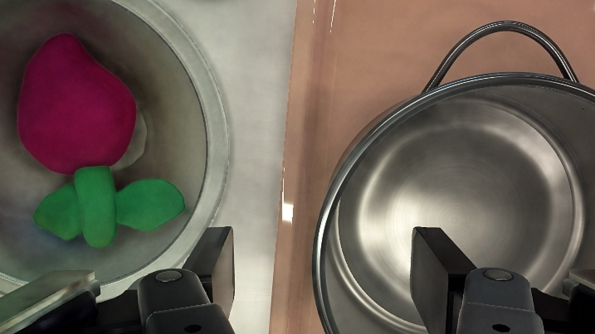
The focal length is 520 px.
Question: Check the distance from my fingertips to the pink plush toy at pixel <68, 84>. Answer in a sentence.
Answer: The distance separating the pink plush toy at pixel <68, 84> from the fingertips is 0.18 meters.

Question: Along the approach axis only, how far from the fingertips to point <460, 146>? Answer in a sentence.
Answer: Projected onto the approach axis, the distance from the fingertips to point <460, 146> comes to 0.07 meters.

Question: Before approaching point <488, 12>, how far must I move horizontally and vertically to be lined up? Answer in a sentence.
Answer: The sideways and vertical offset from the gripper's axis to point <488, 12> is 0.07 meters right and 0.08 meters up.

Question: What's the offset between my fingertips and point <324, 128>, per axis of my own frame? Answer in a sentence.
Answer: For the tool tip to get to point <324, 128>, move it 0.00 meters right, 0.03 meters up and 0.07 meters forward.

Question: Which way, and how far, should the hand shift sideways to be centered on point <460, 146>? Answer in a sentence.
Answer: The sideways correction needed to align the end effector with point <460, 146> is 0.06 meters right.

Question: gripper pushed 0.04 meters where it points... still short of point <488, 12>?
Answer: Yes

